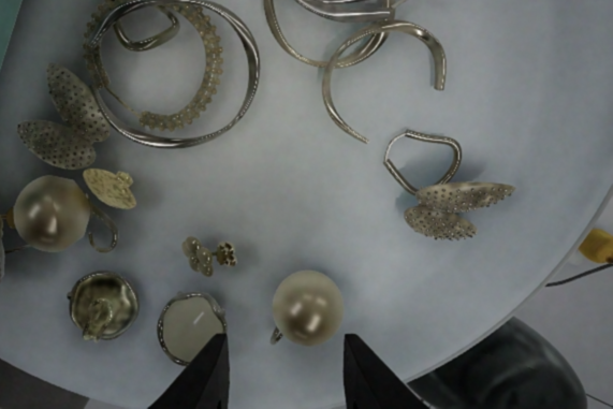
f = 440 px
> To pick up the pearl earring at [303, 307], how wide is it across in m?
Approximately 0.019 m.
